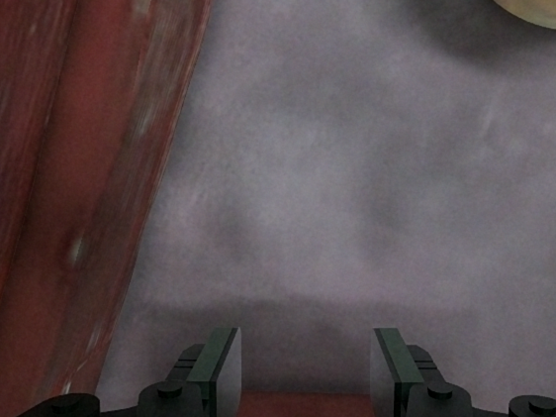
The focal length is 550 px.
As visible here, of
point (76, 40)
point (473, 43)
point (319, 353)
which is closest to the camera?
point (76, 40)

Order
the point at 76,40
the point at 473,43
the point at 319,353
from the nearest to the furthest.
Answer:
the point at 76,40 < the point at 473,43 < the point at 319,353

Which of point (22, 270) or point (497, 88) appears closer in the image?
point (22, 270)

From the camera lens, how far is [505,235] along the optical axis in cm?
18.8

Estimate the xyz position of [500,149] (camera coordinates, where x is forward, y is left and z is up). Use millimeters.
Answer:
(184, -76, 20)

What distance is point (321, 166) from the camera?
0.188m

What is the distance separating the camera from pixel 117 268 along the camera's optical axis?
0.176m

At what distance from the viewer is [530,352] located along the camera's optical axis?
0.195 m

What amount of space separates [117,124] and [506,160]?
0.128 metres

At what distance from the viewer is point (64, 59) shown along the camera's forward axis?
131 millimetres

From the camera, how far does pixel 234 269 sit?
19.6cm

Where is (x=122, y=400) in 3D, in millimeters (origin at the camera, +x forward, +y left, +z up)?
(206, 57, -70)

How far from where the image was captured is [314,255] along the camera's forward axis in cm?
19.3

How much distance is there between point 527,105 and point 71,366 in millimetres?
167

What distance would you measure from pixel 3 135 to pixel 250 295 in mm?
105

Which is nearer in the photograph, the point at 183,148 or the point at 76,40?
the point at 76,40

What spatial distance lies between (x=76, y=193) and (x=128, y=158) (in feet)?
0.057

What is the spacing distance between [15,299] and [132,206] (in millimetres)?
42

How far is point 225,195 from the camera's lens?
19.1 cm

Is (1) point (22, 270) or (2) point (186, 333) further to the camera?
(2) point (186, 333)

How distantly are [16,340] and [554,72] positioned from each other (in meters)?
0.181

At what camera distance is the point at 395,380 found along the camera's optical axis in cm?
11.7

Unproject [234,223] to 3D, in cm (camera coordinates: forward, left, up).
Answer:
(19.3, 1.5, -0.5)
